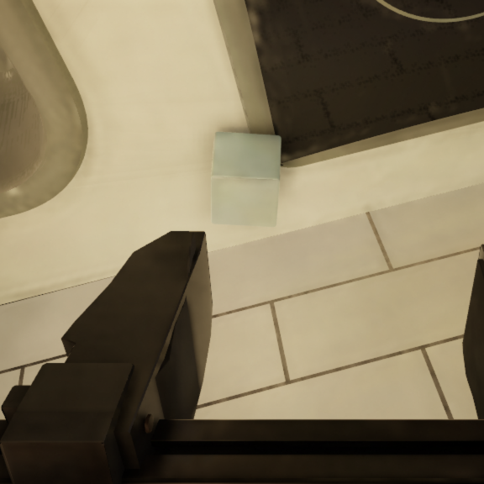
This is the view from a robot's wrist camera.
What's the lateral misalignment of the light blue gray cube seen at <255, 165> relative to the jaws? Report lengths in cm.
Answer: 2.5 cm left
Is the target, the point at <255, 173>, left or right of where the fingers are?
Answer: left
Where along the depth axis is the light blue gray cube seen at <255, 165>, counting from the camera? Report lengths in cm.
Answer: ~19.5 cm
Should the hand be moved left or right to match up with the point at <354, 137>?
Answer: right
Tell the distance of the fingers tips to the point at <3, 154>. Report lengths in cm.
Answer: ~15.8 cm
